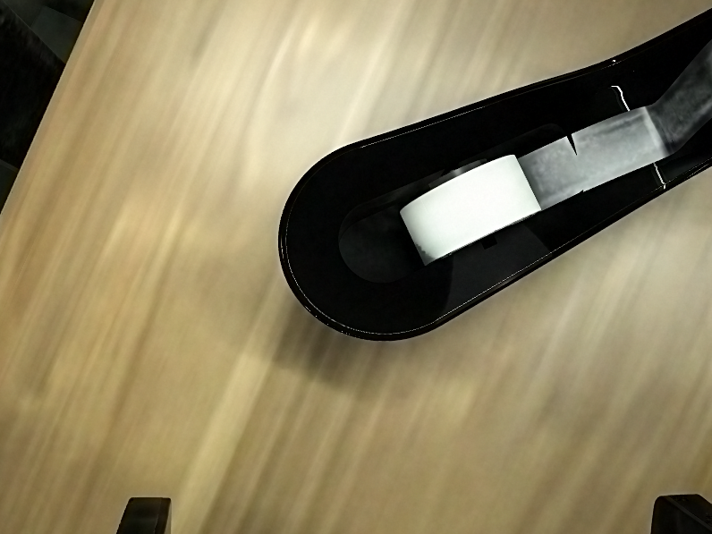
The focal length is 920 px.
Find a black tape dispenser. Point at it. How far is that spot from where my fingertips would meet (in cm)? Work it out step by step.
Where the fingertips would meet: pixel (398, 517), depth: about 16.9 cm
Black tape dispenser: pixel (432, 199), depth: about 28.1 cm
Forward = object depth - fingertip depth = 28.1 - 16.9 = 11.2 cm
Right of the fingertips: about 2.8 cm
Down from the fingertips: about -7.3 cm
Distance = sqrt(forward^2 + right^2 + down^2) = sqrt(11.2^2 + 2.8^2 + (-7.3)^2) = 13.7 cm
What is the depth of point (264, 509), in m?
0.344
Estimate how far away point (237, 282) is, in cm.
34.8
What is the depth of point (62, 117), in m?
0.356
